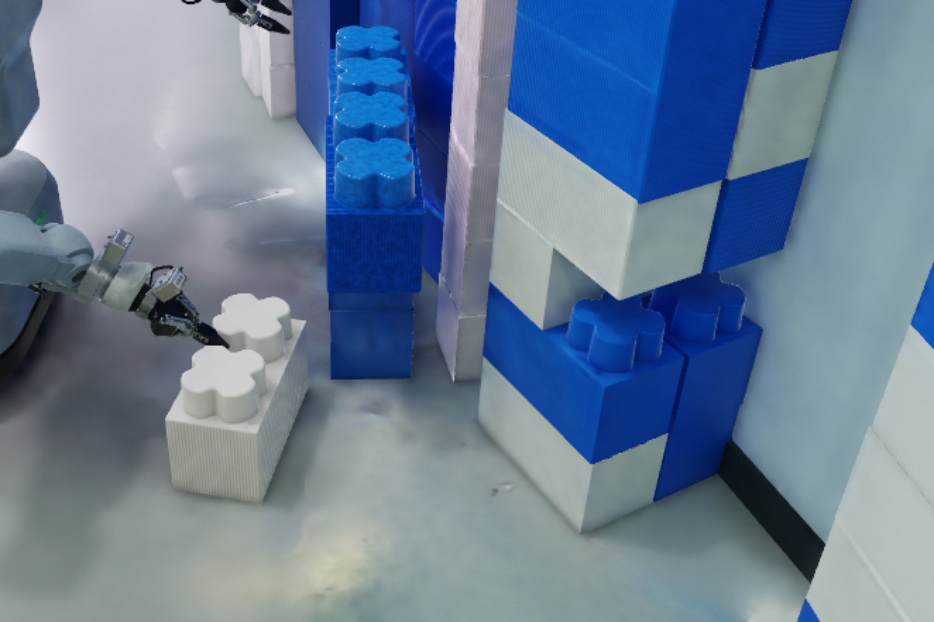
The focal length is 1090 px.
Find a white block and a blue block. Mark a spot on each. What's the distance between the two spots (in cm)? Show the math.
White block: pixel (234, 411), depth ≈ 167.2 cm
Blue block: pixel (387, 254), depth ≈ 167.6 cm
Offset in the image plane ≈ 33.5 cm
Depth offset = 167.6 - 167.2 = 0.4 cm
Distance = sqrt(offset in the image plane^2 + depth offset^2) = sqrt(33.5^2 + 0.4^2) = 33.5 cm
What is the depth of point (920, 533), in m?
1.194
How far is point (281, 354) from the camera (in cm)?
182.0
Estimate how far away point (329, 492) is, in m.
1.780
